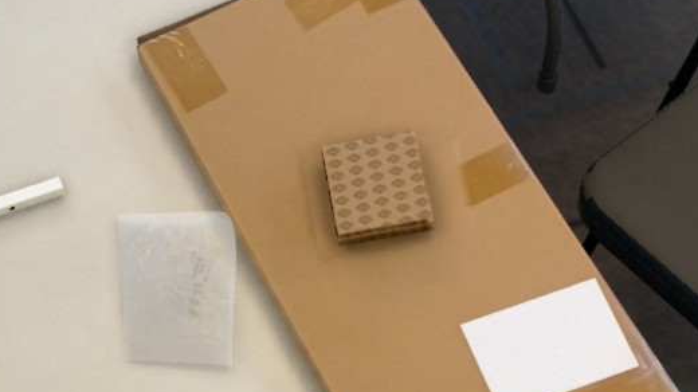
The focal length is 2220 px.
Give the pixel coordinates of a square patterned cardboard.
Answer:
[392, 185]

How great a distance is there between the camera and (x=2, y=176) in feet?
7.896

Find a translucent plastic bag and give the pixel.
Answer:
(171, 306)

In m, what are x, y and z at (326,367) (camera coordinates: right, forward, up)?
(-0.023, 2.251, -0.173)

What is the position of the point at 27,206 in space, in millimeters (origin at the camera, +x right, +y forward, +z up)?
(-347, 2383, -11)

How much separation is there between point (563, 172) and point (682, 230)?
23.58 inches

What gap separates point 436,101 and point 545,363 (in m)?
0.328

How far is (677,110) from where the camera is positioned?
2838 millimetres

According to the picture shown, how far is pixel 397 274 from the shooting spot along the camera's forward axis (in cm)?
229.6

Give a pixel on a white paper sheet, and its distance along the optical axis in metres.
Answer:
(525, 337), 2.250 metres

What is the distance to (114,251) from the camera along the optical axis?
2361mm

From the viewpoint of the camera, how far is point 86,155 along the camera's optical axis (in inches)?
95.48

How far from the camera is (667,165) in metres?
2.782

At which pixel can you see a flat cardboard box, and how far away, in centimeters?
[234, 91], 242.0 centimeters

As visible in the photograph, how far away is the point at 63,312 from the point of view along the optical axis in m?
2.320

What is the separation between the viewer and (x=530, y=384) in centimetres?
222.5
